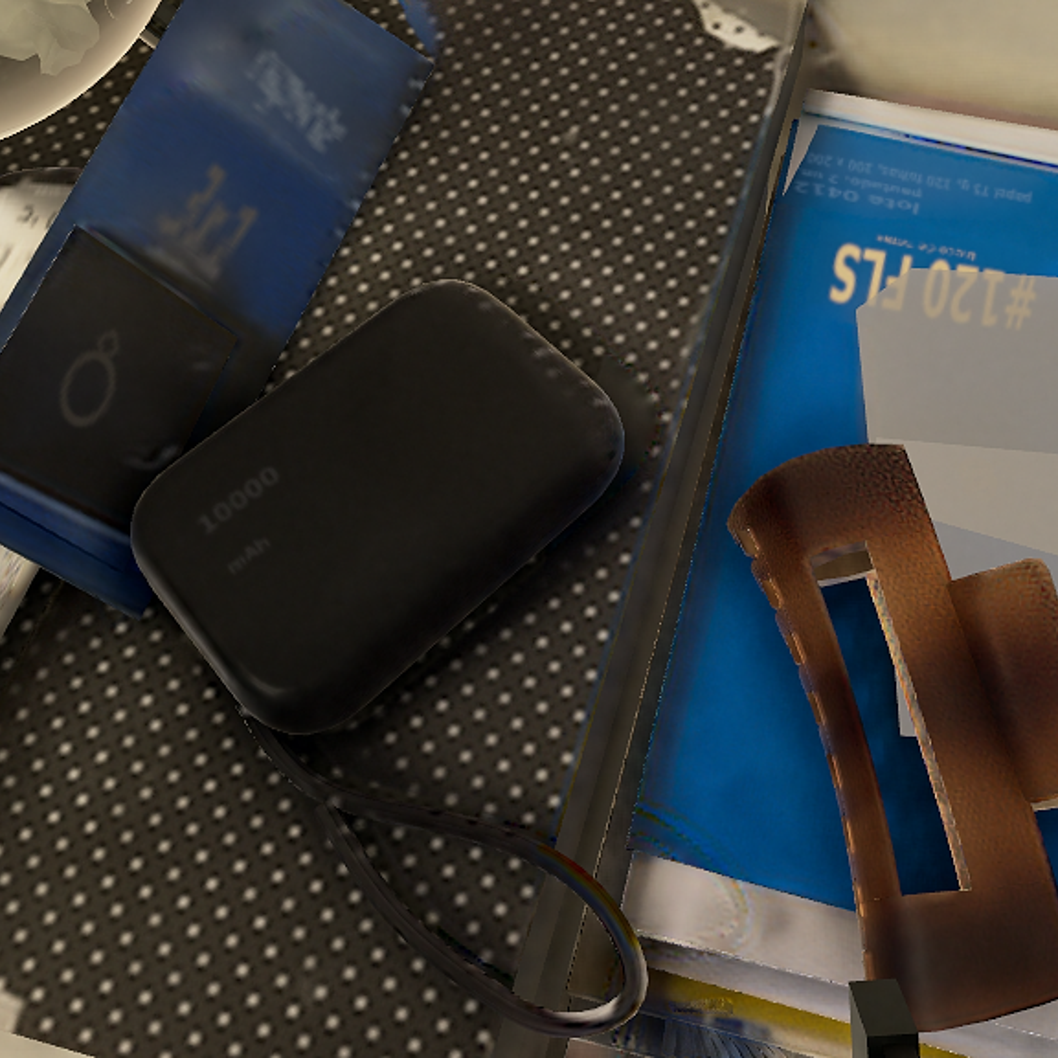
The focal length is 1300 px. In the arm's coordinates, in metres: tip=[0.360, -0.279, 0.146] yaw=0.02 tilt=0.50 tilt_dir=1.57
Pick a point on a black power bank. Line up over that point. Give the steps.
Black power bank: at (427, 483)
Going straight down, the gripper lands at: (907, 1047)
Offset right in the picture ≈ -0.084 m
Offset up in the picture ≈ 0.098 m
Picture right, in the arm's axes = (cos(yaw), sin(yaw)) = (cos(0.02), sin(0.02)) = (1.000, 0.020)
Picture up, in the arm's axes = (-sin(yaw), cos(yaw)) = (-0.020, 1.000)
Move = offset right · picture right + offset up · picture up = -0.084 · (1.000, 0.020) + 0.098 · (-0.020, 1.000) = (-0.086, 0.096) m
Target = tip + move = (0.360, -0.279) + (-0.086, 0.096) = (0.274, -0.183) m
Length of the move = √((-0.086)² + 0.096²) = 0.129 m
Lined up before the move (within 0.02 m)? 0.129 ≥ 0.02, so no
